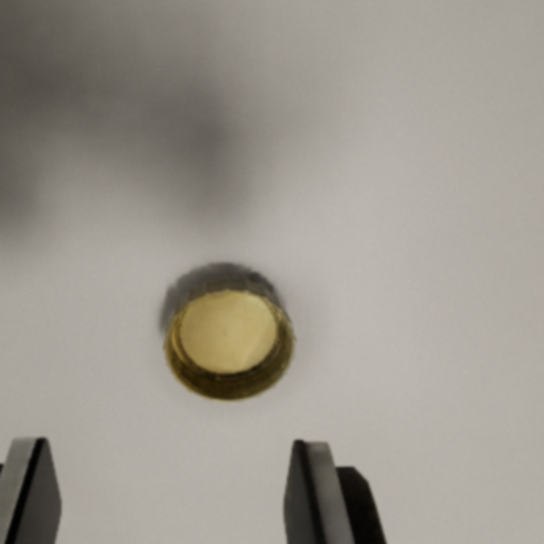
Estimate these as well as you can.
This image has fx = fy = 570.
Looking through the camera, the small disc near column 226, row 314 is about 0.181 m away.
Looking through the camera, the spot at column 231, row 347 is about 0.186 m away.
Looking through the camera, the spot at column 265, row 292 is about 0.172 m away.
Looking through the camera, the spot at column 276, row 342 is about 0.186 m away.
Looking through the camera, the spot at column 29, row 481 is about 0.087 m away.
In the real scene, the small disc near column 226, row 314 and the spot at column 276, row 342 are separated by 0.020 m, point to point.
